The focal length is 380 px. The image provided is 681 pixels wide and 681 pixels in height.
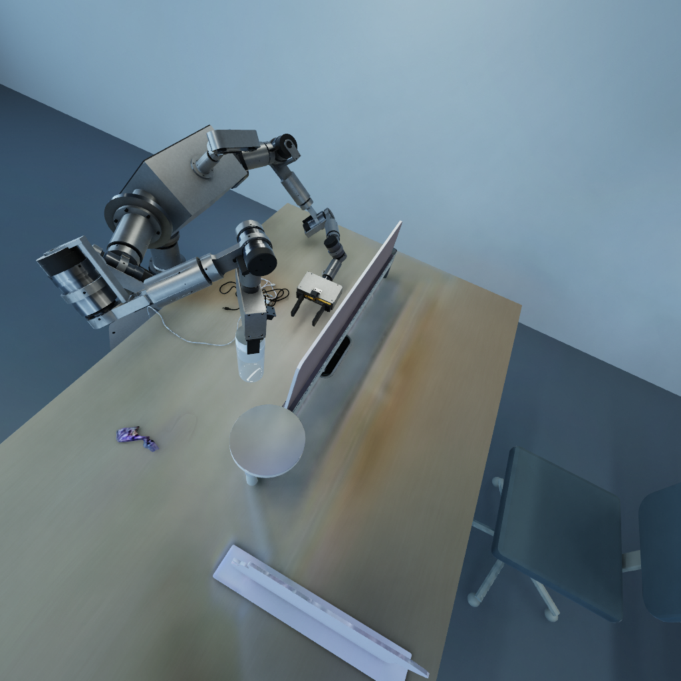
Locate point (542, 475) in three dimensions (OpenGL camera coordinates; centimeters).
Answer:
(80.1, -53.5, -150.4)

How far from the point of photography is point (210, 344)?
1.260 metres

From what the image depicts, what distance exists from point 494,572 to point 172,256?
182.7 centimetres

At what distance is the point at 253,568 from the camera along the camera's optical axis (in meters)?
0.729

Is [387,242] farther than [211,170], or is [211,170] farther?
[387,242]

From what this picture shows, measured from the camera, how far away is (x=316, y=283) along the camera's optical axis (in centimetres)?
134.7

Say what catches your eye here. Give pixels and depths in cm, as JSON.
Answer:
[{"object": "clear plastic container", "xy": [249, 373], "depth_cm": 97.6}, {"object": "purple wrapper", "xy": [132, 433], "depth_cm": 103.3}, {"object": "round grey disc", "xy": [273, 437], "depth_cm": 95.0}, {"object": "mauve divider panel", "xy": [304, 374], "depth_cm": 99.3}]

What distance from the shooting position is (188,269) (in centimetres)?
63.0

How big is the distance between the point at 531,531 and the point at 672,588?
0.392 meters

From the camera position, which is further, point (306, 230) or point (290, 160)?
point (306, 230)

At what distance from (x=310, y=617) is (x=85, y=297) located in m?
0.815

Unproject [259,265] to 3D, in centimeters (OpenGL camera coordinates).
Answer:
(-13.5, 12.6, -63.3)

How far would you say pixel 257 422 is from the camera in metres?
0.967

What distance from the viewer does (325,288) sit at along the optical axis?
4.399ft

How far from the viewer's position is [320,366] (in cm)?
112.8

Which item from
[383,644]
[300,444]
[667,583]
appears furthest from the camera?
[667,583]

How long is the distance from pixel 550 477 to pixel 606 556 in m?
0.294

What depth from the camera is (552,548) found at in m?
1.336
